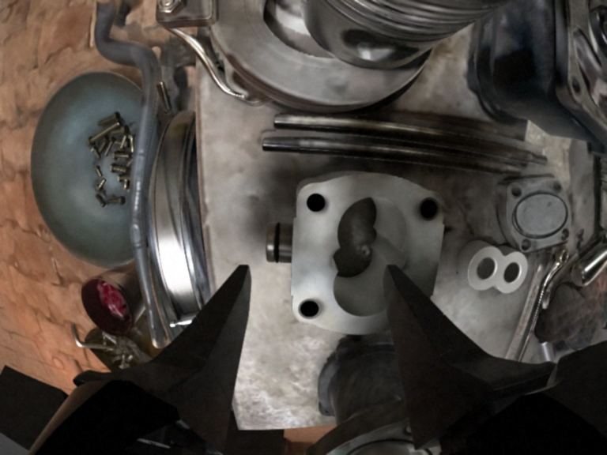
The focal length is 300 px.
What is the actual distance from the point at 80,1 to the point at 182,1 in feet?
2.289

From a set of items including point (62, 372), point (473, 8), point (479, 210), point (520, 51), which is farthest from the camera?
point (62, 372)

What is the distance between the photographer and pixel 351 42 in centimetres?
14.0

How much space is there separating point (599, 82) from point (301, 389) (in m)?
0.365

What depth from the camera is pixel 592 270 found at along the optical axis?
225mm

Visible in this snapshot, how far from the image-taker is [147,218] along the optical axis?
11.86 inches

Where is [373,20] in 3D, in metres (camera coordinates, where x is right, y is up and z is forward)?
(0.030, 0.089, 0.105)

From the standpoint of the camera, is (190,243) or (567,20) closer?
(567,20)

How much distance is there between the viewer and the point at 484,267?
0.800 ft

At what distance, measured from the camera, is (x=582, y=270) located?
0.231 metres

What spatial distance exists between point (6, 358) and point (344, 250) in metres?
1.757

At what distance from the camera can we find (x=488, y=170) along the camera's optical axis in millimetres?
221

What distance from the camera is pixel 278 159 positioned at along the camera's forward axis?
0.229 m

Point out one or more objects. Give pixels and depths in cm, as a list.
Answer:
- grey bent hose [107,12]: 36.2 cm
- grey pump housing [396,223]: 19.0 cm
- grey cover plate [539,205]: 22.1 cm
- long metal rod [480,163]: 21.9 cm
- figure eight bushing [498,271]: 22.9 cm

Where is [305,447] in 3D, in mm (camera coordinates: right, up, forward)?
(6, -716, 793)

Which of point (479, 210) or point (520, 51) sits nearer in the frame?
point (520, 51)

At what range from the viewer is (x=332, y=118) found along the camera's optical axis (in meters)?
0.213

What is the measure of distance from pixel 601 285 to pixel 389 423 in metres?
0.345
